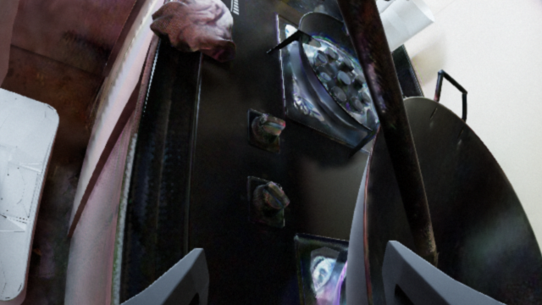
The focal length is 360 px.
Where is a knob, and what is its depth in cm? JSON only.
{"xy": [273, 196], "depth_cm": 37.4}
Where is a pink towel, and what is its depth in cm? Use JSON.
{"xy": [197, 21], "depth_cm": 42.5}
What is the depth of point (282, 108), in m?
0.49
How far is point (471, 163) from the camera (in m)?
0.45
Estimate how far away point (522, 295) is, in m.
0.43
